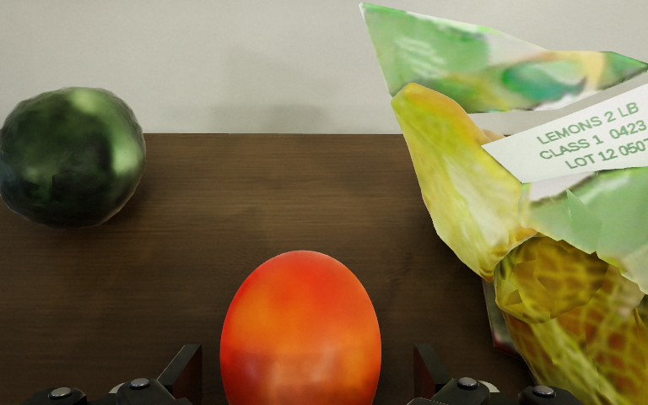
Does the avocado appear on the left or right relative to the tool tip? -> left
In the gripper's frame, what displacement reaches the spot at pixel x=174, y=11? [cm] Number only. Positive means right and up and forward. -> (-10.8, 19.4, 20.7)
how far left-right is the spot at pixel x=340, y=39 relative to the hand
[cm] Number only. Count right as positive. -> 1.8
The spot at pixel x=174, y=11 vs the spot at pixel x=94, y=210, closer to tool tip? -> spot at pixel x=94, y=210
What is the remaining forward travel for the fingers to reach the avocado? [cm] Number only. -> 2.9
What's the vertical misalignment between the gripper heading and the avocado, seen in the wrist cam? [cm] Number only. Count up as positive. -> 8.1
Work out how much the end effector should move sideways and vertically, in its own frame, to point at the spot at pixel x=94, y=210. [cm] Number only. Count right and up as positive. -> (-9.9, 5.4)
